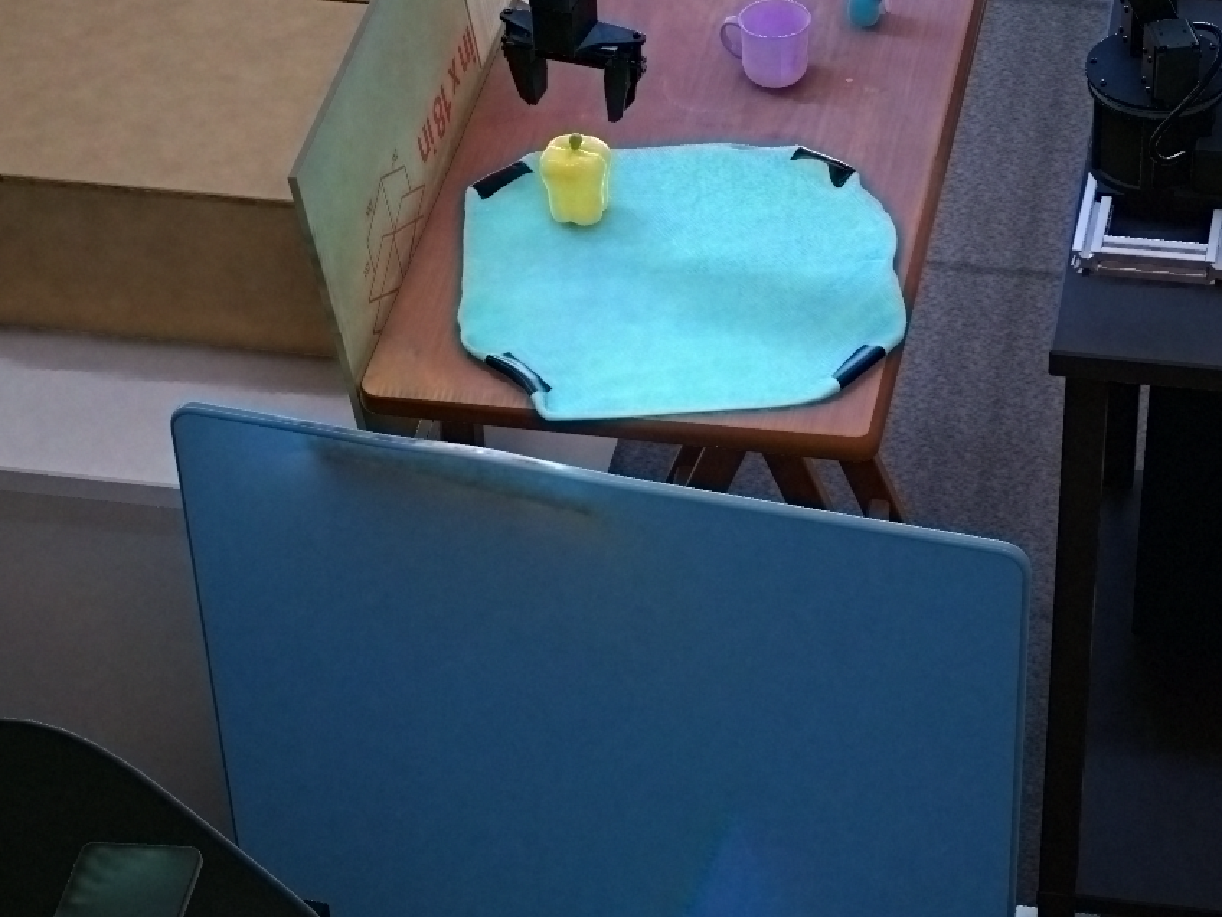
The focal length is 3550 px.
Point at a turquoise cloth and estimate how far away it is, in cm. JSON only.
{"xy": [748, 281], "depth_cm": 237.8}
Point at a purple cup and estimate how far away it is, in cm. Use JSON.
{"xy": [774, 39], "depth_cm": 252.0}
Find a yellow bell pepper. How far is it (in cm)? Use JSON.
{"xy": [565, 157], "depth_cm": 240.2}
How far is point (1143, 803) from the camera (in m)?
2.77
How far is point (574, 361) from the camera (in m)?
2.32
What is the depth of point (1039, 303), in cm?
350.0
